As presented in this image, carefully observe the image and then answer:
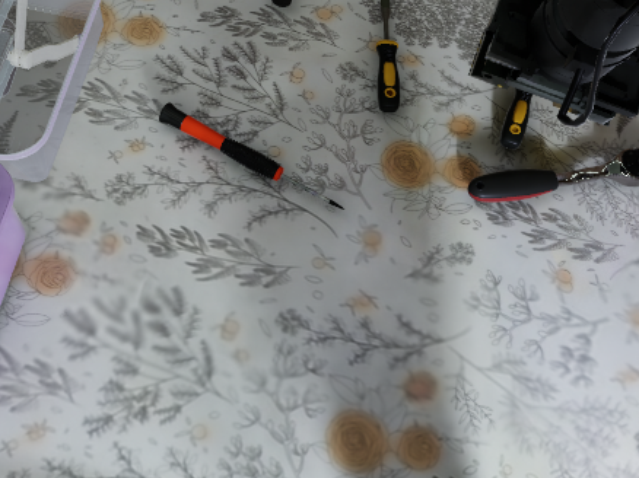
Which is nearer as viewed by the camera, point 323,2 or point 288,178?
point 288,178

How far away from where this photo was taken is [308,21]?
59.2cm

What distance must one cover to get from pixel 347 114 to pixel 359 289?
5.36 inches

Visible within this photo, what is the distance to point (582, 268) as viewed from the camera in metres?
0.537

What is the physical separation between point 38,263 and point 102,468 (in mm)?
139

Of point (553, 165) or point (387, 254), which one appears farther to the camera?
point (553, 165)

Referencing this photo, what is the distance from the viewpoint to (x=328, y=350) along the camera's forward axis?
1.623 feet

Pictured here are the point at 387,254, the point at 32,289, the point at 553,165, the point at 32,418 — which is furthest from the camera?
the point at 553,165

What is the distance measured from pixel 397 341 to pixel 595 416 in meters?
0.139

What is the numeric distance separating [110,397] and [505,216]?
296 millimetres

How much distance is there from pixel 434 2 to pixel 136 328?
34.7 cm

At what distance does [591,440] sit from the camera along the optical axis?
1.610ft

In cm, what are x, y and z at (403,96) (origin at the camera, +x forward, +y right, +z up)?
(57.5, 6.3, 10.7)

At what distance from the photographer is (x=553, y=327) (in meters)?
0.518

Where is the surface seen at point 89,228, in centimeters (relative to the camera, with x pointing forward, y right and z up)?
(50.9, -15.2, 0.7)

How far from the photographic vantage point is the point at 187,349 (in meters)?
0.485

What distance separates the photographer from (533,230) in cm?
54.4

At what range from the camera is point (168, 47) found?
56.9cm

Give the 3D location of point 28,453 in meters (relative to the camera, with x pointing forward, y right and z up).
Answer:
(0.451, -0.172, -0.127)

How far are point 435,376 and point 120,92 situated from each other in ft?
0.977

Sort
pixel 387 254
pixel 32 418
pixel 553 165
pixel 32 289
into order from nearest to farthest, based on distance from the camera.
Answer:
pixel 32 418, pixel 32 289, pixel 387 254, pixel 553 165

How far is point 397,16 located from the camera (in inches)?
23.74

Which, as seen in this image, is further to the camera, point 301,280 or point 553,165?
point 553,165
